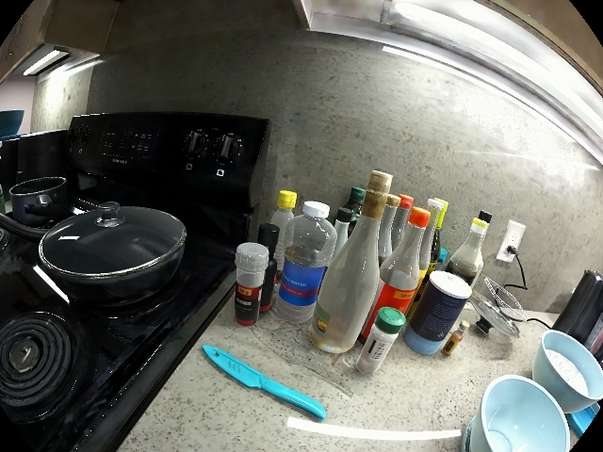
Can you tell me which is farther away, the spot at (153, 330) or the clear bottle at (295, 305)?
clear bottle at (295, 305)
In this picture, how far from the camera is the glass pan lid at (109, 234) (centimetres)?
26.9
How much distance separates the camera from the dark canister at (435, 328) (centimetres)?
34.7
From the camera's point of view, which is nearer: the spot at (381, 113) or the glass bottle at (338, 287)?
glass bottle at (338, 287)
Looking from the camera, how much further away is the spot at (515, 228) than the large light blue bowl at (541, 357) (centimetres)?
23.5
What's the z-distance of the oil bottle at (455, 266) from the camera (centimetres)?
39.2
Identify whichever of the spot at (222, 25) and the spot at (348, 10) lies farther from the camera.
spot at (222, 25)
